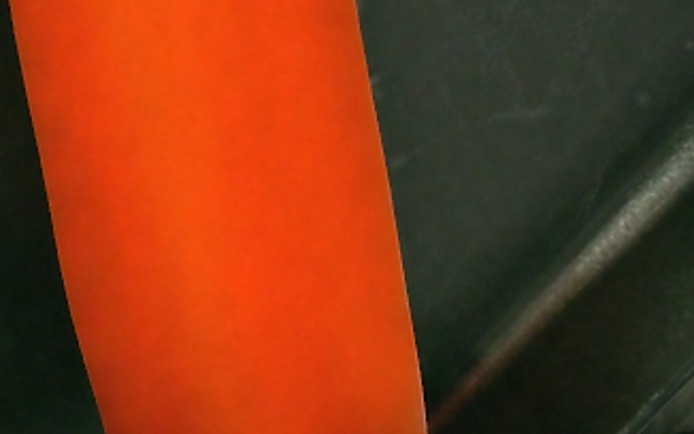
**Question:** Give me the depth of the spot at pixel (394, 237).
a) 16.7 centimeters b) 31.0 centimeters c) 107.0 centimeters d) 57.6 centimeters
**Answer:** a

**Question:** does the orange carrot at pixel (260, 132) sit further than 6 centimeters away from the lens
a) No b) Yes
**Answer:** b

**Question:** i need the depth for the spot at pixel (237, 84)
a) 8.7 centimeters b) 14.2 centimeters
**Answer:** b

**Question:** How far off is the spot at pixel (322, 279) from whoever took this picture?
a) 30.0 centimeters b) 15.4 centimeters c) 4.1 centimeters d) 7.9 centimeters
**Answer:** b

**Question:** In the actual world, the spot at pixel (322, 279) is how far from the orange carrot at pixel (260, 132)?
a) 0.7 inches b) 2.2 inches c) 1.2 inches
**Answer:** a

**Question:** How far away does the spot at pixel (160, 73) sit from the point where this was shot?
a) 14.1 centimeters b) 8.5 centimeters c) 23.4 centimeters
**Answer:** a

